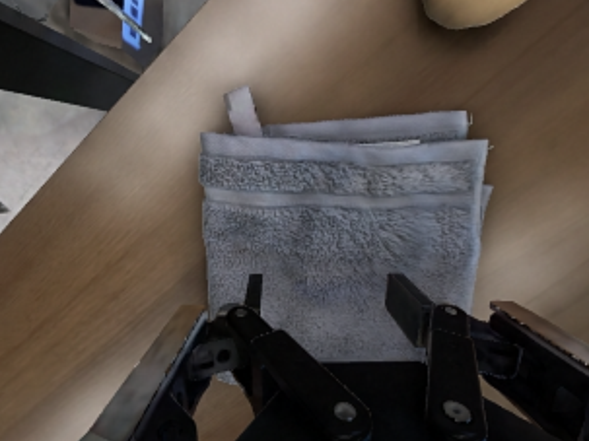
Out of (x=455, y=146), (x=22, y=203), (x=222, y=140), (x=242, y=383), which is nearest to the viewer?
(x=242, y=383)

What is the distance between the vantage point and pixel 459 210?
0.184 metres

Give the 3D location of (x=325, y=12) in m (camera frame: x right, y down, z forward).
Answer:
(0.014, -0.116, 0.171)

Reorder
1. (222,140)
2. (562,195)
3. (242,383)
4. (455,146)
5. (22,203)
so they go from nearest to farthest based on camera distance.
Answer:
(242,383) < (222,140) < (455,146) < (562,195) < (22,203)

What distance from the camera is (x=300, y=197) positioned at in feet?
0.563

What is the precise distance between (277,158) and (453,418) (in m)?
0.133

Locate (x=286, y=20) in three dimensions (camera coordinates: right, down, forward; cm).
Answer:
(-0.7, -11.3, 17.0)

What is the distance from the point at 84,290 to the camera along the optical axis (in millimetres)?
198

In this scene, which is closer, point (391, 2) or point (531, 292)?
point (391, 2)

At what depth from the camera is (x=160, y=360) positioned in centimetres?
7.9

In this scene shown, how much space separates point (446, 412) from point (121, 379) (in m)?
0.246

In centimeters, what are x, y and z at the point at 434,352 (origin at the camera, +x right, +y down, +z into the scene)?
(4.0, 3.9, 8.9)

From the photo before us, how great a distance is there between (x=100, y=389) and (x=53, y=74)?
377 mm

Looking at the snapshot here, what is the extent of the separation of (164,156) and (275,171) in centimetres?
7.6

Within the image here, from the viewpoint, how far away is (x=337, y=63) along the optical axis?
177 mm

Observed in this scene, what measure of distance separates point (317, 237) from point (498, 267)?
135 millimetres

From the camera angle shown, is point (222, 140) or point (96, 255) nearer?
point (222, 140)

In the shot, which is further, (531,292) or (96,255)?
(531,292)

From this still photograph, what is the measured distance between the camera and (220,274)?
0.181 m

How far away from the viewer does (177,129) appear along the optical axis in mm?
178

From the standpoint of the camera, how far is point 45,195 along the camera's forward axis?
0.181 m

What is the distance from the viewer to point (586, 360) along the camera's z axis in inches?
3.53

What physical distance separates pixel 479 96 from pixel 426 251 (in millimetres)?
97
